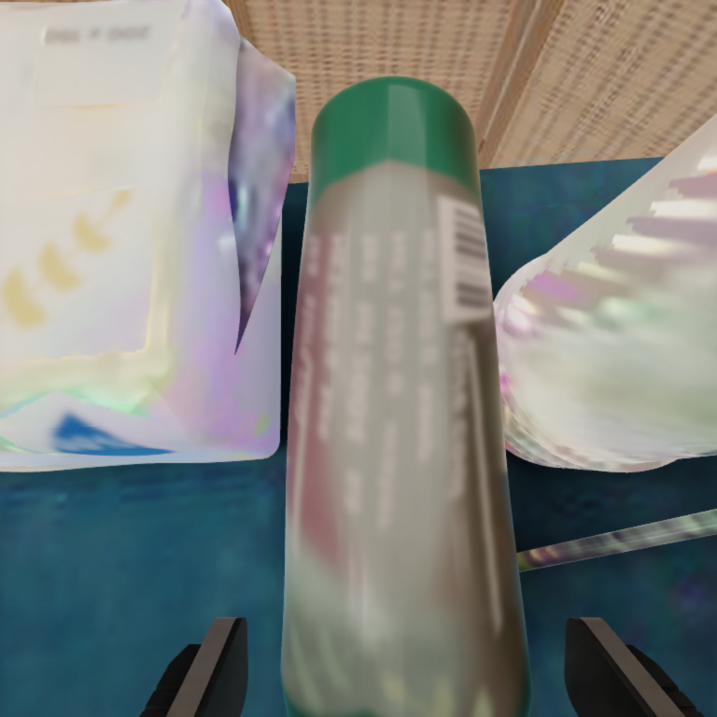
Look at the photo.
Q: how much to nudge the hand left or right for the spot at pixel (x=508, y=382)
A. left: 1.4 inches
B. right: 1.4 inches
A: B. right: 1.4 inches
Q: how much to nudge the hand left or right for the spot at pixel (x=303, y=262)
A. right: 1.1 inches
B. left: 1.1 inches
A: B. left: 1.1 inches
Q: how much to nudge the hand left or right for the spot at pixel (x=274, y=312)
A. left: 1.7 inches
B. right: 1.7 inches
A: A. left: 1.7 inches
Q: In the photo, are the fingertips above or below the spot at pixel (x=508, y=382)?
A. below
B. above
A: A. below
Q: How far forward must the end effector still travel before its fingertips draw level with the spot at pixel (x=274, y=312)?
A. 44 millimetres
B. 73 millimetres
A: A. 44 millimetres
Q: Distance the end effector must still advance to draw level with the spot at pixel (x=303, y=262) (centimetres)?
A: 2.4 centimetres
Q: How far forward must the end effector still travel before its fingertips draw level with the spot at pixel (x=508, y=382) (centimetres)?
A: 2.4 centimetres
